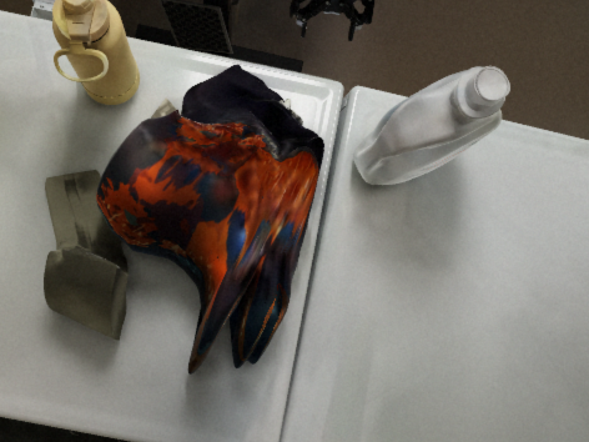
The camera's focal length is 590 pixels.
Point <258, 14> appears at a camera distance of 7.3 ft.
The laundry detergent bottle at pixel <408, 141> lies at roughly 2.6 ft from the camera.
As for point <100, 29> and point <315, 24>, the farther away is point <315, 24>.
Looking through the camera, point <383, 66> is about 7.4 ft away.
